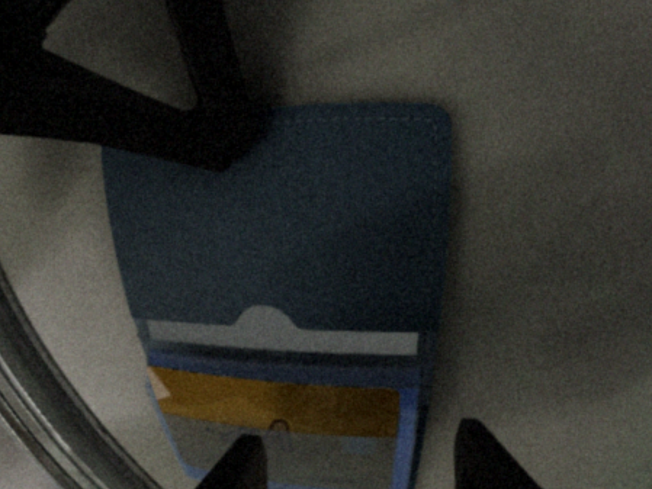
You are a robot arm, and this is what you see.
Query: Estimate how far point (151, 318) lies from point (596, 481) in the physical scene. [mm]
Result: around 221 mm
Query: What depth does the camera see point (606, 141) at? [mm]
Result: around 78 mm
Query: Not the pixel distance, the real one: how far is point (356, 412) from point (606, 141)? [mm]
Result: around 111 mm
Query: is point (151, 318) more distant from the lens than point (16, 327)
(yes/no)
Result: no
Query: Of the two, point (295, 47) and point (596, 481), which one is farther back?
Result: point (596, 481)
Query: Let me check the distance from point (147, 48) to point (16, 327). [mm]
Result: around 170 mm
